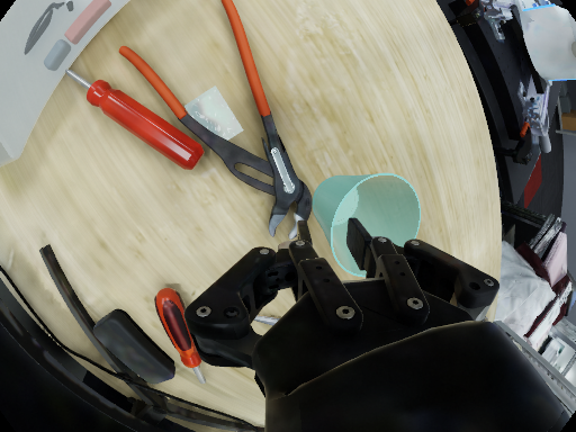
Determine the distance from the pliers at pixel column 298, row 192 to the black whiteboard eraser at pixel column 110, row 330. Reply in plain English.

Looks like 25.8cm.

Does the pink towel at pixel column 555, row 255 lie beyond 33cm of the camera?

Yes.

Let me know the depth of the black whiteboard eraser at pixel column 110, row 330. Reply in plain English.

The black whiteboard eraser at pixel column 110, row 330 sits about 19.7cm away.

